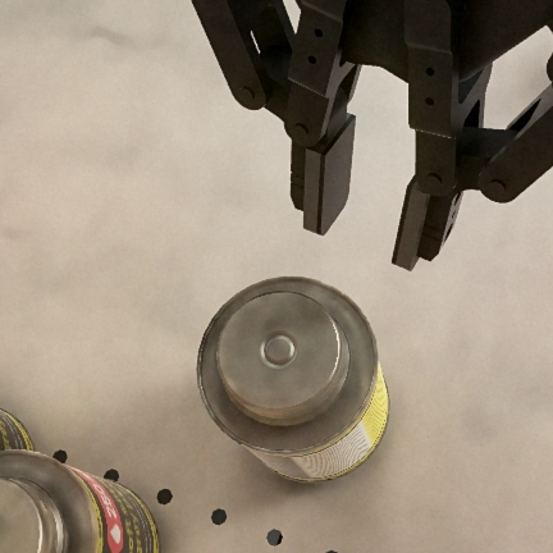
[request] Any idea how wide the shelf can @ <324, 379> is?
[reply] 64 millimetres
